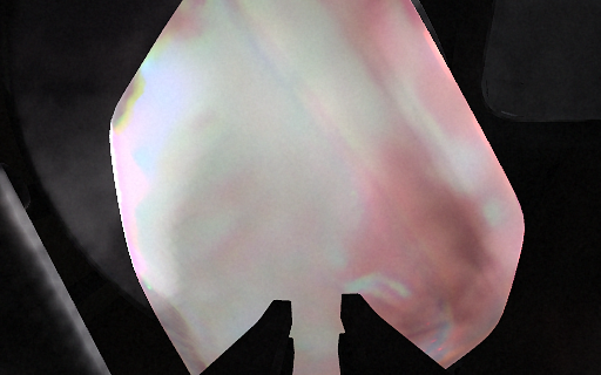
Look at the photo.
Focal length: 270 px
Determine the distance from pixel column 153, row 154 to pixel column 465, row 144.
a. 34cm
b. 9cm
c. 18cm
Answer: b. 9cm
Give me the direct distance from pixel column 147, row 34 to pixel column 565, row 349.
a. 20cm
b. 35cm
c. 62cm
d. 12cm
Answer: c. 62cm
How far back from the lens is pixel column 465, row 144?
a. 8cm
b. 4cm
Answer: a. 8cm
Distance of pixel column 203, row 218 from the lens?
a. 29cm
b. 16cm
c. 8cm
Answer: c. 8cm
